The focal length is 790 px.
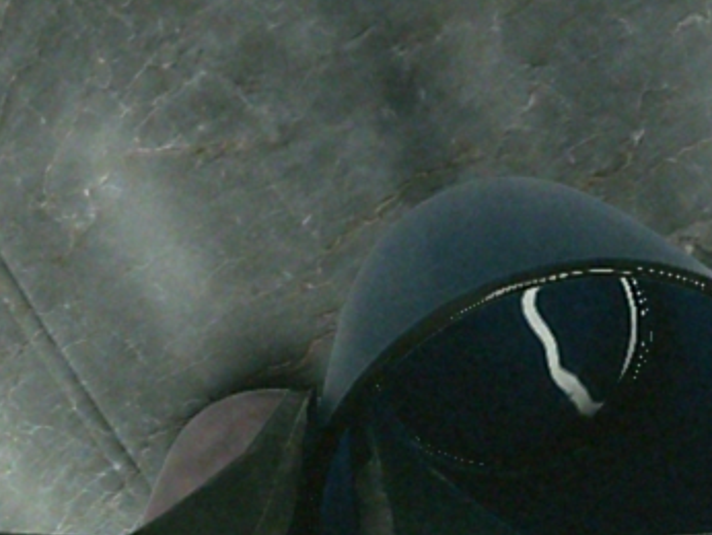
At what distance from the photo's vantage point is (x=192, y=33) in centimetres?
23.5

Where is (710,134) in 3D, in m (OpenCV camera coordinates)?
(0.120, -0.047, 0.250)

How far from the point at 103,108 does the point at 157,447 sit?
125mm

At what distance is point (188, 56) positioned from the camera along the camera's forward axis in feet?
0.780

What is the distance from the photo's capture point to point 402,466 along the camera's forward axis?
10.1 cm

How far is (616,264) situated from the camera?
10.6 centimetres

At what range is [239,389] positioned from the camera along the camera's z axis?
275 mm

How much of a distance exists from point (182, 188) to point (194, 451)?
0.276 feet

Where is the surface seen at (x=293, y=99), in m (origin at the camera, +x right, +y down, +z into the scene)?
(-0.019, -0.052, 0.243)

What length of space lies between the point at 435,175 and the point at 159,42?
0.317ft

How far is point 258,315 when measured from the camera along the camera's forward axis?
26.6cm

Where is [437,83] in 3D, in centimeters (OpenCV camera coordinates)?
(2.5, -5.8, 24.3)

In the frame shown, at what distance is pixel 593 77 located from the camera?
24.3cm

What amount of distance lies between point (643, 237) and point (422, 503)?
6.1 cm

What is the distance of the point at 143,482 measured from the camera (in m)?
0.287

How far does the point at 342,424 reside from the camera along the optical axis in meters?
0.113
